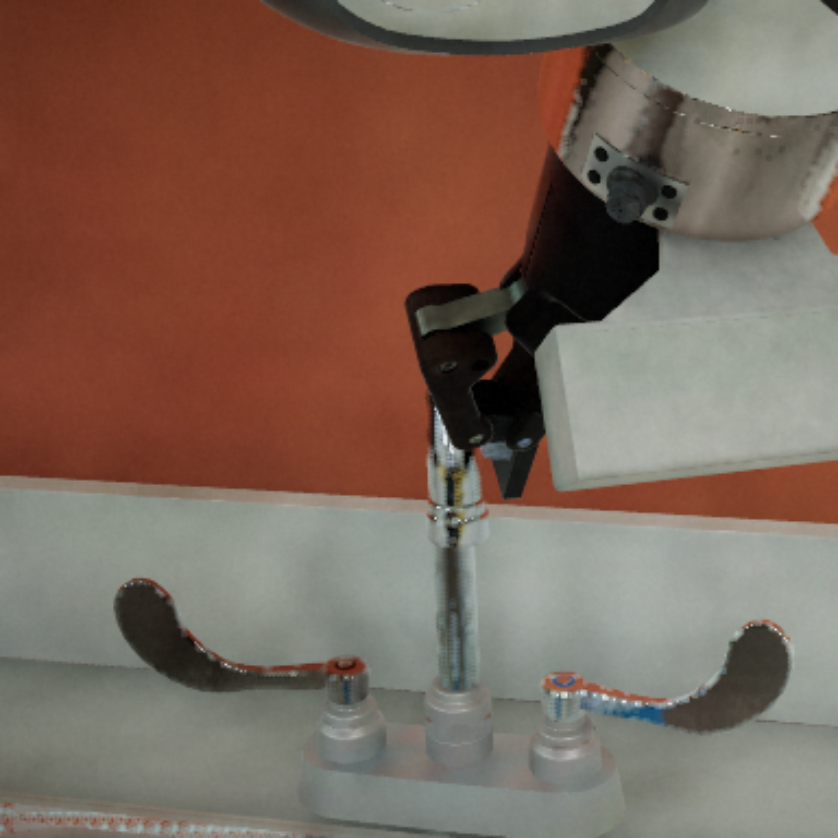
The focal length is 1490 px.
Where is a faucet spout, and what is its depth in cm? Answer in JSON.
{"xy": [455, 588], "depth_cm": 65.3}
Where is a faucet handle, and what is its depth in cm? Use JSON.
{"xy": [747, 686], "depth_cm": 62.3}
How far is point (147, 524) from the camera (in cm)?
78.7
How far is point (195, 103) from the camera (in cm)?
72.3
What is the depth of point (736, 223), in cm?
37.0
